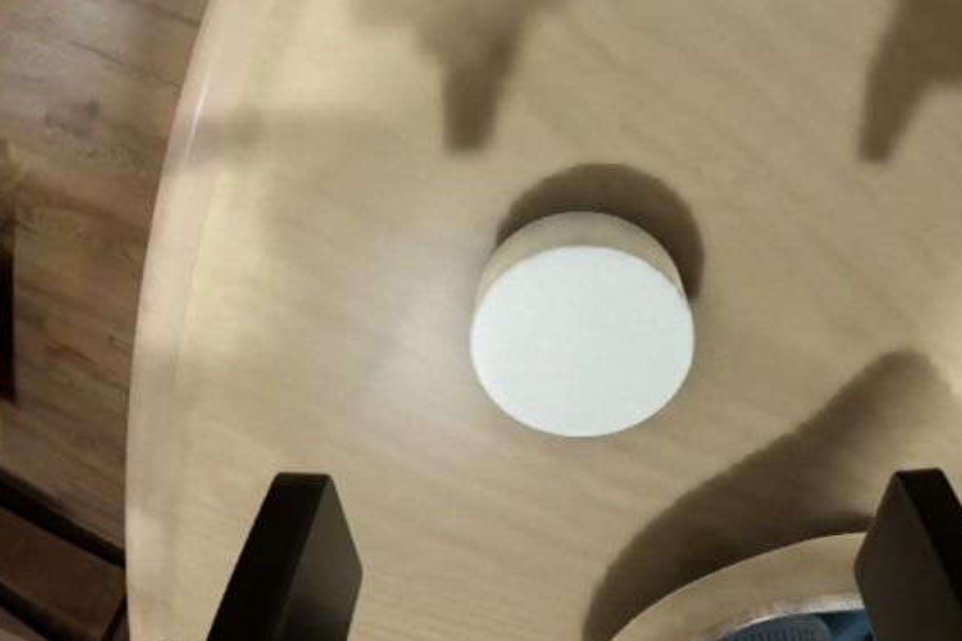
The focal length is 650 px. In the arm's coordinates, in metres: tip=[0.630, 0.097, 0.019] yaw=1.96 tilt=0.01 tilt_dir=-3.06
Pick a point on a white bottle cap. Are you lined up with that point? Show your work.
White bottle cap: pixel (624, 334)
Going straight down, the gripper lands at: (598, 334)
Offset right in the picture: about 0.004 m
Offset up in the picture: about 0.000 m
Picture right, in the arm's axes = (cos(yaw), sin(yaw)) = (cos(1.96), sin(1.96)) = (-0.379, 0.925)
Picture up, in the arm's axes = (-sin(yaw), cos(yaw)) = (-0.925, -0.379)
Move = offset right * picture right + offset up * picture up = 0.004 * (-0.379, 0.925) + 0.000 * (-0.925, -0.379) = (-0.002, 0.004) m
Goal = tip + move = (0.630, 0.097) + (-0.002, 0.004) = (0.628, 0.101) m
Distance to move = sqrt((-0.002)^2 + 0.004^2) = 0.004 m
Lined up (within 0.02 m)? 0.004 < 0.02, so yes
